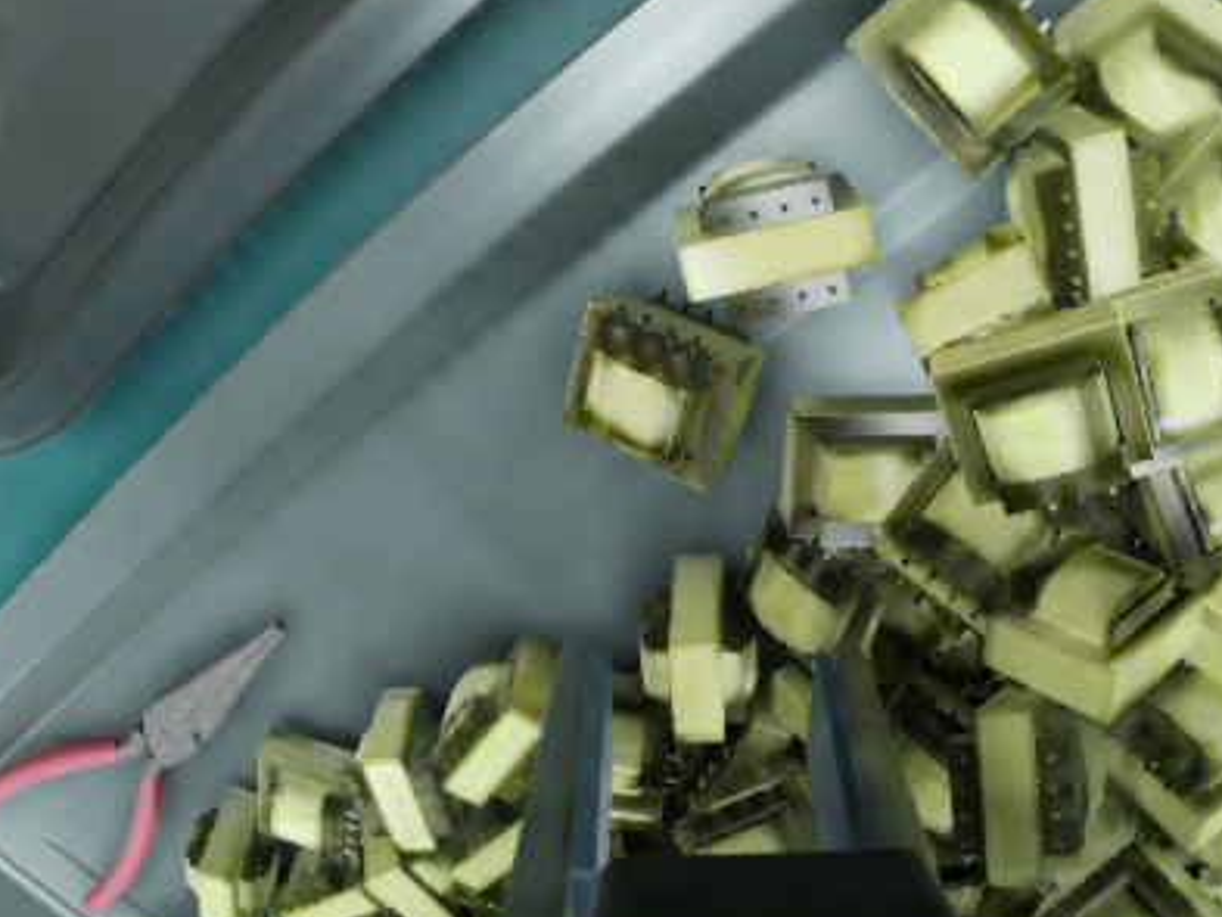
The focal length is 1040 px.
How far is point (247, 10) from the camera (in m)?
0.14
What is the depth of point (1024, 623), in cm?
12.2
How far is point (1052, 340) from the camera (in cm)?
12.1
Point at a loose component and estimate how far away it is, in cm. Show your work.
Pixel: (694, 629)
Opposite edges: (641, 649), (754, 649)
Size in pixels = 754 − 641 = 113 px
Actual size ≈ 1.8 cm
Depth = focal length × actual size ÷ size in pixels = 1040 × 1.8 ÷ 113 = 16.6 cm
